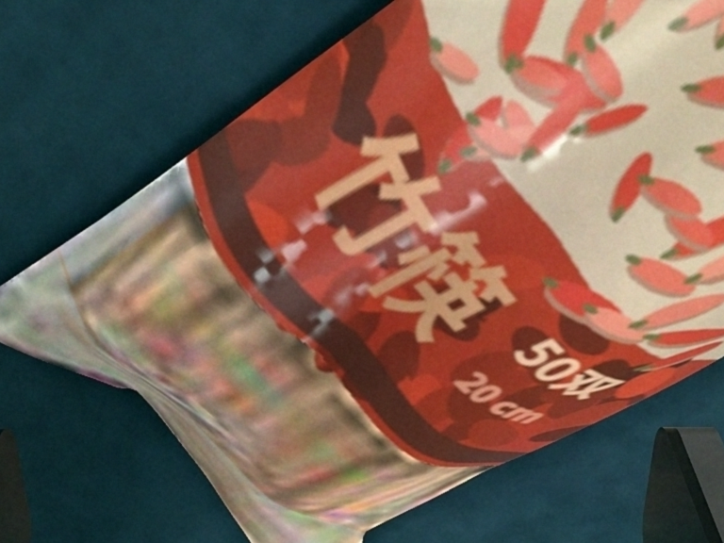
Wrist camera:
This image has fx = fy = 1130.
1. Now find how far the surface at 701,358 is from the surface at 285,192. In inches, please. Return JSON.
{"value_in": 4.0}
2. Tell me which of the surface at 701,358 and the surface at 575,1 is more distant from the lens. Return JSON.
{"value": "surface at 701,358"}
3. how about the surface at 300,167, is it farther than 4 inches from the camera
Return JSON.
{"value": true}
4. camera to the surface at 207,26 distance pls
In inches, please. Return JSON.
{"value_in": 9.3}
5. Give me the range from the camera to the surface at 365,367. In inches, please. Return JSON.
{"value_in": 9.5}
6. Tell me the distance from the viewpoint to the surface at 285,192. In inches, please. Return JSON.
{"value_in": 9.0}
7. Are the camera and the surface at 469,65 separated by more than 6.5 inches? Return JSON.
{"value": true}
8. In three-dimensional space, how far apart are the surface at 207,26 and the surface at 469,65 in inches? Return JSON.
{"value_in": 2.4}
